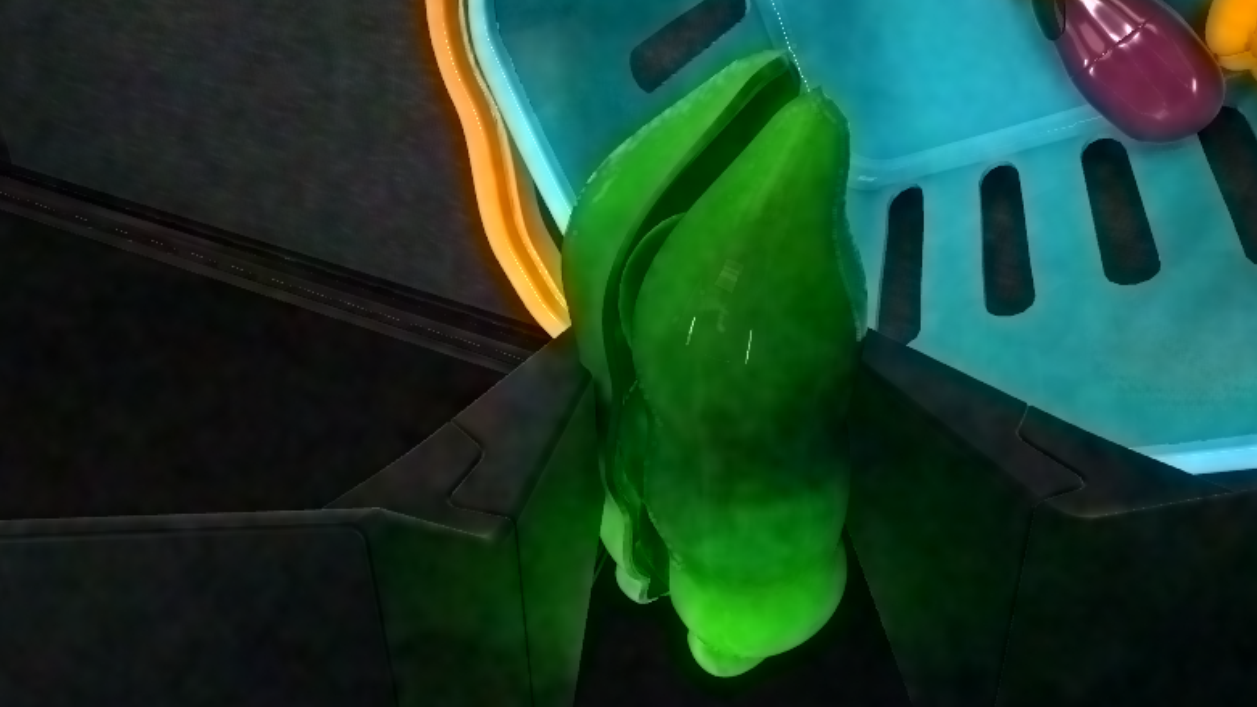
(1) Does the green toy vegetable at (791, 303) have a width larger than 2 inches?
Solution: Nope.
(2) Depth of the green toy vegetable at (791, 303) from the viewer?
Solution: About 2.8 inches from the camera.
